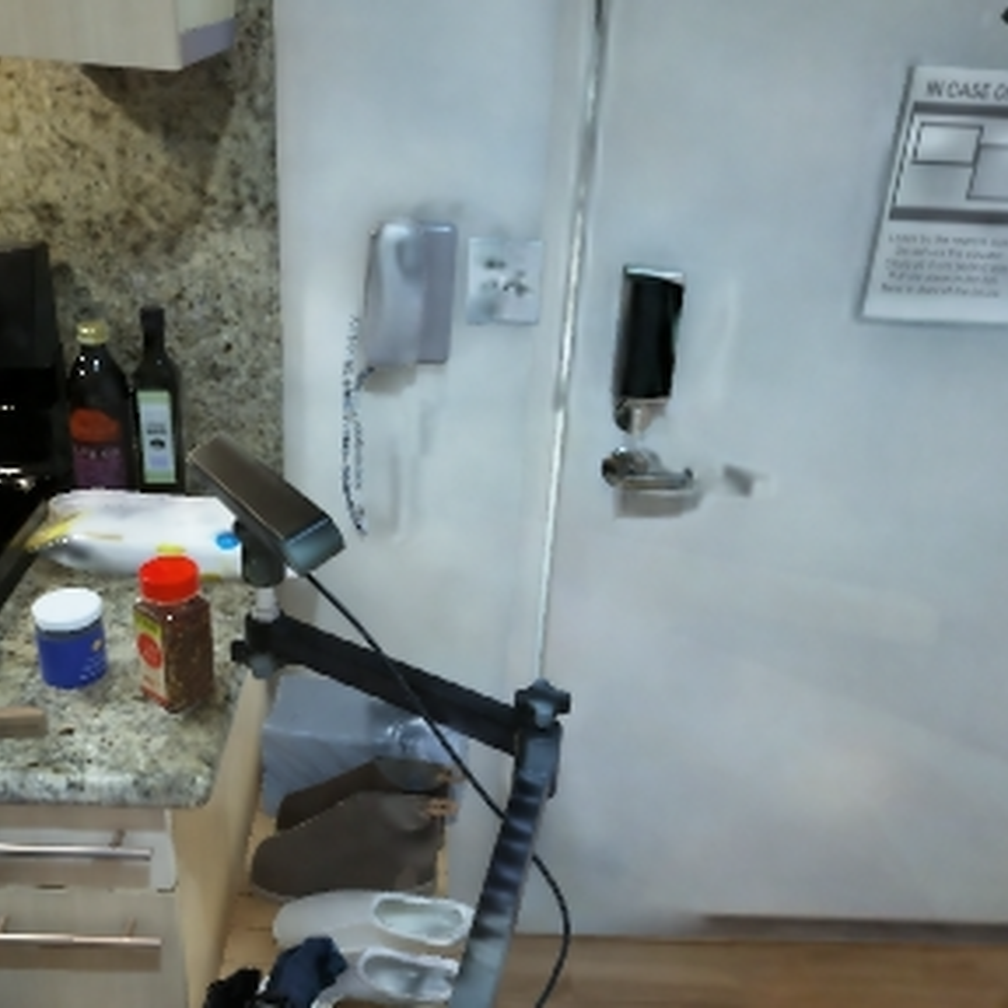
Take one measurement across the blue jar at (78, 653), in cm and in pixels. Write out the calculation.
Actual size ≈ 6.4 cm
Endpoints: (38, 658), (104, 651)
Size in pixels = sqrt((104 - 38)^2 + (658 - 651)^2) = 66 px
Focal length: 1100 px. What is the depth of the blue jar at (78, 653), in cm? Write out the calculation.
Depth = focal length * actual size / size in pixels = 1100 * 6.4 / 66 = 106.7 cm
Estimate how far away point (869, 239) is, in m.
1.393
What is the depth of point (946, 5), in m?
1.272
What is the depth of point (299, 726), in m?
1.464
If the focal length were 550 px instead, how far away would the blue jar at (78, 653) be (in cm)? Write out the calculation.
Depth = focal length * actual size / size in pixels = 550 * 6.4 / 66 = 53.3 cm
